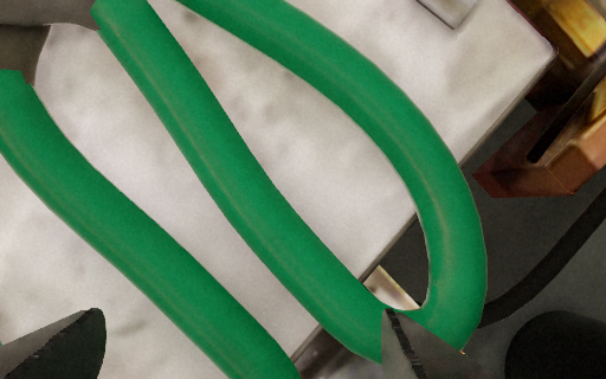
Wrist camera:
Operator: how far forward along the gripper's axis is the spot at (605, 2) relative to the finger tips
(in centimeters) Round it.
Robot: 35
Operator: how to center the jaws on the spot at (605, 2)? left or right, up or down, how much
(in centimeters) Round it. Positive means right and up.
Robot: (19, 4)
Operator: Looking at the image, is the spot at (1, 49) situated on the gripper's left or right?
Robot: left
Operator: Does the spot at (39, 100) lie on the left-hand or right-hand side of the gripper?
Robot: left
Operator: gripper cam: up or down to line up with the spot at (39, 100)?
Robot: up
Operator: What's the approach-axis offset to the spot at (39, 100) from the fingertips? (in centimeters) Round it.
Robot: 5
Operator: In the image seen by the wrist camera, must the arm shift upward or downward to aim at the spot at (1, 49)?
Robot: up
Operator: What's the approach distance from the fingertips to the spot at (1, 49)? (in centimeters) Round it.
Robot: 5
